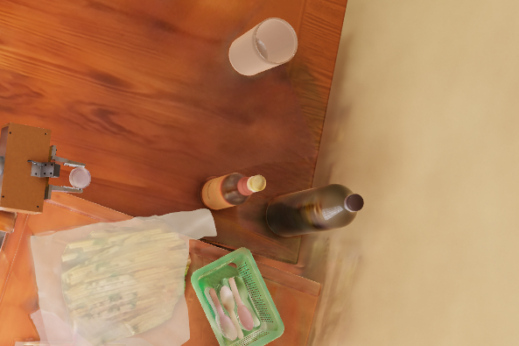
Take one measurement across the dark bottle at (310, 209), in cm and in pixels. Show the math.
Physical span: about 9.1 cm
Opposite edges: (307, 190), (315, 232)
Span in the image = sqrt((315 - 307)^2 + (232 - 190)^2) = 43 px
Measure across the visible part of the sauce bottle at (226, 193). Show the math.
Physical span: about 6.8 cm
Opposite edges: (222, 176), (230, 206)
Span in the image = sqrt((230 - 222)^2 + (206 - 176)^2) = 31 px
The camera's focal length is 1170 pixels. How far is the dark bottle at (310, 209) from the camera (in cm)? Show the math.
Distance = focal length * physical span / span in the image = 1170 * 9.1 / 43 = 247.6 cm
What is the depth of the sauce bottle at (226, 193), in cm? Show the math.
Distance = focal length * physical span / span in the image = 1170 * 6.8 / 31 = 256.6 cm
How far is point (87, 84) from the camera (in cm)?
254.2
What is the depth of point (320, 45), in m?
2.757
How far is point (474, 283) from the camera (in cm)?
203.0
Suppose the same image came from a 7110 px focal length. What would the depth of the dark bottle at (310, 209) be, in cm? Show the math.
Distance = focal length * physical span / span in the image = 7110 * 9.1 / 43 = 1504.7 cm
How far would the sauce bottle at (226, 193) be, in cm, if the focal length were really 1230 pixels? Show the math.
Distance = focal length * physical span / span in the image = 1230 * 6.8 / 31 = 269.8 cm
